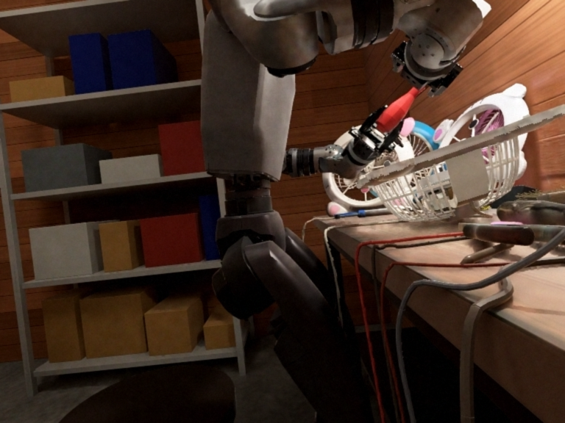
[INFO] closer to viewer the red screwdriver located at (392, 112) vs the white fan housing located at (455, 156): white fan housing
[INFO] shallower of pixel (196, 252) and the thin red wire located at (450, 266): thin red wire located at (450, 266)
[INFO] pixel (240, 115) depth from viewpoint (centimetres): 51
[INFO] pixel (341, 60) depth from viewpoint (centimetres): 189
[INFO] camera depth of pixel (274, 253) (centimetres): 47
